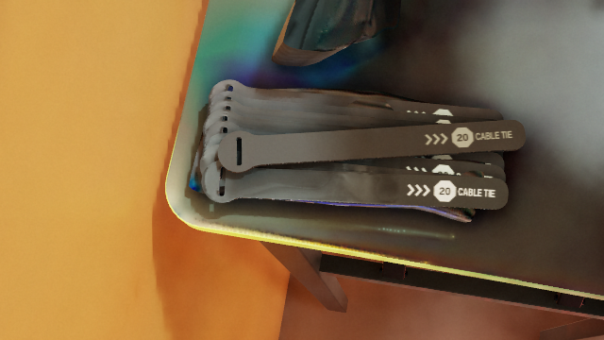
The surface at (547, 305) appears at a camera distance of 690 millimetres.
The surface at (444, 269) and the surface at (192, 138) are 200 millimetres apart.
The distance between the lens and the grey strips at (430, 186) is 474 millimetres.
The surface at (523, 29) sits 517 millimetres from the camera.
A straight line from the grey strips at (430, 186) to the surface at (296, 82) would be 126 millimetres long.
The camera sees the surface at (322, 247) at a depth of 493 millimetres.
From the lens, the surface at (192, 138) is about 524 millimetres away.
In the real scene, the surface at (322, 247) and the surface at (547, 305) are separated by 304 millimetres, point to point.
